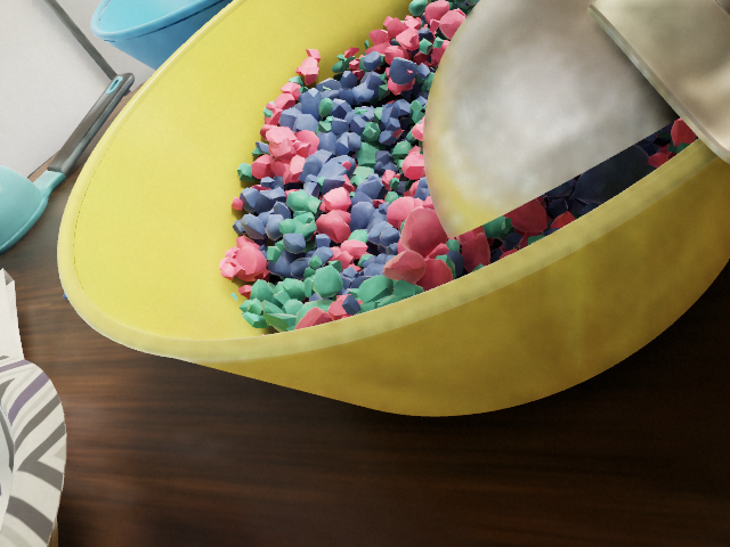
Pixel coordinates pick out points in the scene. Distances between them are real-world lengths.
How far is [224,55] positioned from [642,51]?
157 millimetres

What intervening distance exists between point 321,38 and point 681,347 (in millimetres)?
144

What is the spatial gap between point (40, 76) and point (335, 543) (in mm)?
1522

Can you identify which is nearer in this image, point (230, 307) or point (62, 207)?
point (230, 307)

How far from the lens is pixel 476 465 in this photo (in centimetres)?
14.4

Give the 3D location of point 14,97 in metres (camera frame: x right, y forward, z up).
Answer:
(-0.716, 1.434, 0.360)

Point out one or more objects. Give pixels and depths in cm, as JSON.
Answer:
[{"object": "teal scoop", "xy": [17, 209], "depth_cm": 35.6}]

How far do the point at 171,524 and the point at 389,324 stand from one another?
11.5 centimetres

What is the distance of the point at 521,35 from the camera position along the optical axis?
9.4 cm

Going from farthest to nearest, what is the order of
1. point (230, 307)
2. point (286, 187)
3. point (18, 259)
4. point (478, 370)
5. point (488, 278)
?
point (18, 259)
point (286, 187)
point (230, 307)
point (478, 370)
point (488, 278)

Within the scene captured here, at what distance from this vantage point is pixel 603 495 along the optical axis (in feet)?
0.419

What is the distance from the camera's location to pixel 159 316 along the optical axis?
0.145m

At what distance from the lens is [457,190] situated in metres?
0.104

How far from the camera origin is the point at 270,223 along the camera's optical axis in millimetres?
189

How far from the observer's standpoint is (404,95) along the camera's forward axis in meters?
0.207

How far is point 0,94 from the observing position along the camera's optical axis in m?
1.421

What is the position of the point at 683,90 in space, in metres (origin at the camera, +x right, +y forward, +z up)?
(0.037, 0.081, 0.021)

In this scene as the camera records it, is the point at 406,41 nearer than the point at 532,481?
No
